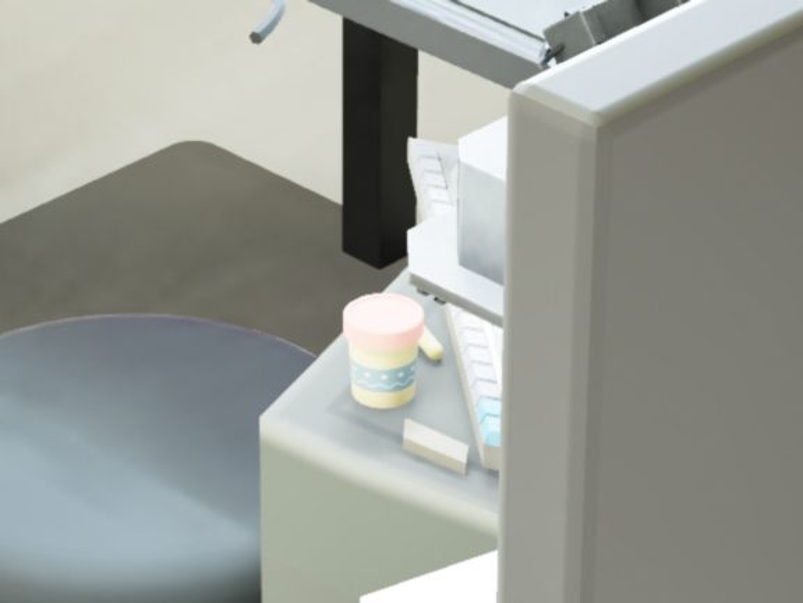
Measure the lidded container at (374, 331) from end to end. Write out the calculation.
Actual span ≈ 6.5 cm
Edges: (383, 293), (383, 407)
Apparent span = 407 - 293 = 114 px
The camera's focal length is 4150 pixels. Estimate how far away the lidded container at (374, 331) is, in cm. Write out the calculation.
Depth = focal length * actual span / apparent span = 4150 * 6.5 / 114 = 236.6 cm
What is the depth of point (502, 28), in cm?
253.1
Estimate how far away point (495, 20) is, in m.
2.54
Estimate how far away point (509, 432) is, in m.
0.94
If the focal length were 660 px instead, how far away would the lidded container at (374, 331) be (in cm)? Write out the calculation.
Depth = focal length * actual span / apparent span = 660 * 6.5 / 114 = 37.6 cm
